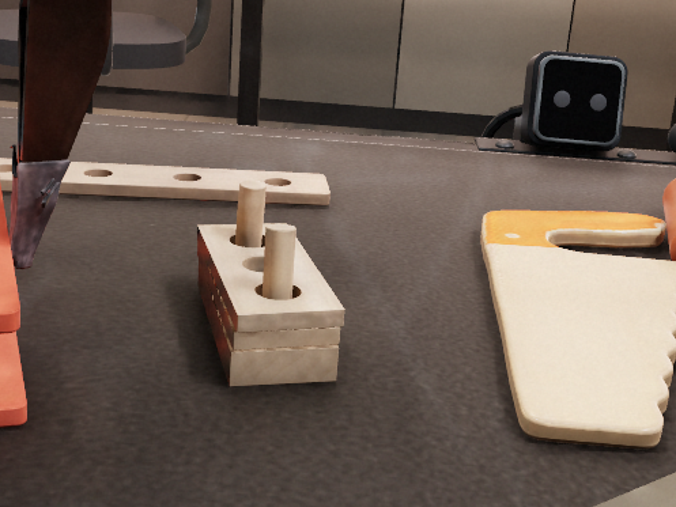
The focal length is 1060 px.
The distance between the lens and the small block at (268, 373) is 27.9 cm.
Along the camera's viewing axis, the toy saw at (566, 386) is 27.7 cm out.
Seen from the camera, the light wooden plank at (166, 186) lies at a depth of 41.8 cm.
For the spot at pixel (148, 499) versus the spot at pixel (22, 207), closer to the camera is the spot at pixel (148, 499).
The depth of the spot at pixel (245, 132) is 53.4 cm.
